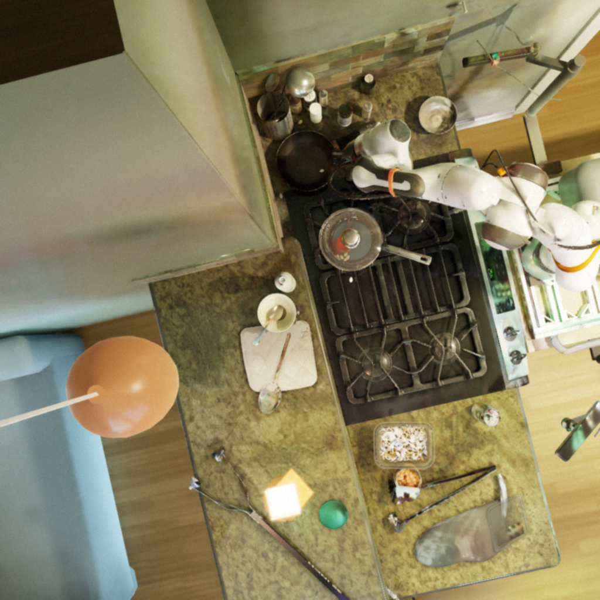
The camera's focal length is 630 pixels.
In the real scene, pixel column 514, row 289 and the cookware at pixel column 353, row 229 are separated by 61 centimeters, point to point.
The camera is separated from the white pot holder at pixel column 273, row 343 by 189 centimeters.
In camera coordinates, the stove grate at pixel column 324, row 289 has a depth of 204 centimeters.
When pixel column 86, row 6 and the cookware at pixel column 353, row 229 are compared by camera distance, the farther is pixel column 86, row 6.
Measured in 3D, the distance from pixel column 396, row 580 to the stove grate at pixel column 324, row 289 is 97 centimeters.
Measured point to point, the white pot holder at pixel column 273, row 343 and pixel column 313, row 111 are 75 centimeters apart.
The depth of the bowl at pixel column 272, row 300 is 188 centimeters.
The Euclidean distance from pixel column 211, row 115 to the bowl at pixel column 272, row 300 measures 93 centimeters.
